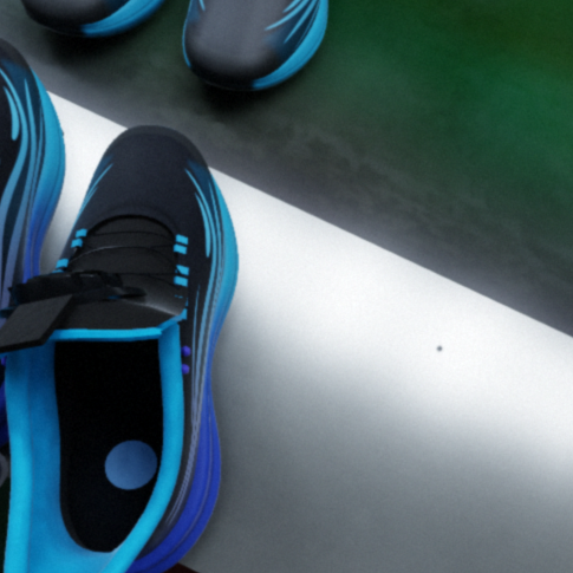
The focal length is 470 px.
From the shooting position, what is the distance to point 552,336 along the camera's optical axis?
1.063ft

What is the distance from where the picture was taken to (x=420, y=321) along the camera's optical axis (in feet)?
1.054

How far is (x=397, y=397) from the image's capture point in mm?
303

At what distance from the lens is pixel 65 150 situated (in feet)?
1.138

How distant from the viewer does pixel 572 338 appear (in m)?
0.324

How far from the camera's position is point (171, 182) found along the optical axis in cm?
28.3

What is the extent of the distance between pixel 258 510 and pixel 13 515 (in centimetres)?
13.4

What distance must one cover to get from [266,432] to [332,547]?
0.254 ft

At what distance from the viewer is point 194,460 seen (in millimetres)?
240

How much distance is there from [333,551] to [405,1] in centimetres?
43.1

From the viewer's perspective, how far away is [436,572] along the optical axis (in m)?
0.270

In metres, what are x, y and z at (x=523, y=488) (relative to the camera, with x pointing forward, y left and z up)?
(0.289, -0.151, -0.129)

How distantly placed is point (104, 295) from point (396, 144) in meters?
0.268

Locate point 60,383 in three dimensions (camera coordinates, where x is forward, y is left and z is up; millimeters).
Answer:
(252, 120, -52)

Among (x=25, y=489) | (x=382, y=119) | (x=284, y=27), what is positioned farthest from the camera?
(x=382, y=119)

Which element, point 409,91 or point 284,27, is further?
point 409,91

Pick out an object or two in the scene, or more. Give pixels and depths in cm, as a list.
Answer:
- shoe [142, 242]: 24.9 cm

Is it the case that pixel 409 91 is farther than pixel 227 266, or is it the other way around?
pixel 409 91
